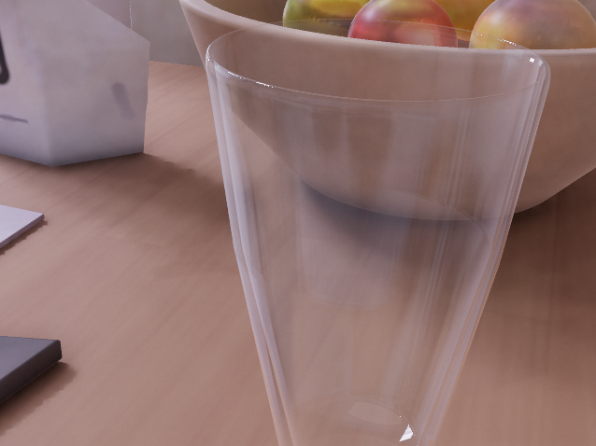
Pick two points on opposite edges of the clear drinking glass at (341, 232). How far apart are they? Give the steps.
Real size ≈ 5.5 cm
Endpoints: (231, 232), (507, 232)
Apparent size = 507 - 231 = 276 px
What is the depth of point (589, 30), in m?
0.371
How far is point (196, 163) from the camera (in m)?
0.475
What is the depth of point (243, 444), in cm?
25.3
